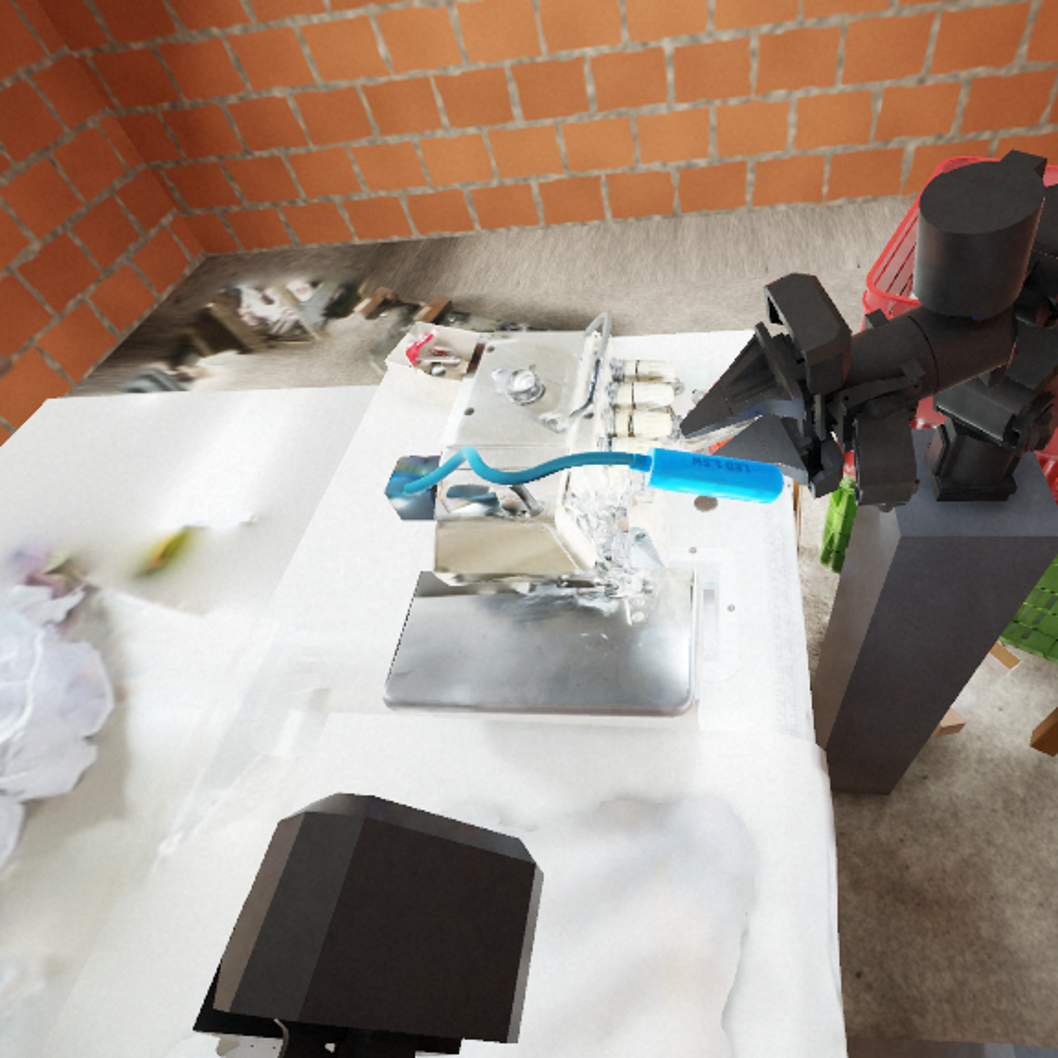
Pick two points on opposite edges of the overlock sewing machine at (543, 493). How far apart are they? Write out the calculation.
Actual size ≈ 28.1 cm
Edge pixels: (542, 721), (545, 332)
Apparent size = √((545 − 542)² + (721 − 332)²) = 389 px
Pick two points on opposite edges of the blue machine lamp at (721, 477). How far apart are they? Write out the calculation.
Actual size ≈ 7.9 cm
Edge pixels: (650, 467), (783, 486)
Apparent size = √((783 − 650)² + (486 − 467)²) = 134 px
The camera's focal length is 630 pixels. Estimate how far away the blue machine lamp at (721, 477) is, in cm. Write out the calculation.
Depth = focal length × actual size ÷ apparent size = 630 × 7.9 ÷ 134 = 37.1 cm
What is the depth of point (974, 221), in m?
0.314
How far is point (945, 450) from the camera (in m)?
0.561
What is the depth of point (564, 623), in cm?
44.6
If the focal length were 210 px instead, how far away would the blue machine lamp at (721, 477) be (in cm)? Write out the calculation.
Depth = focal length × actual size ÷ apparent size = 210 × 7.9 ÷ 134 = 12.4 cm
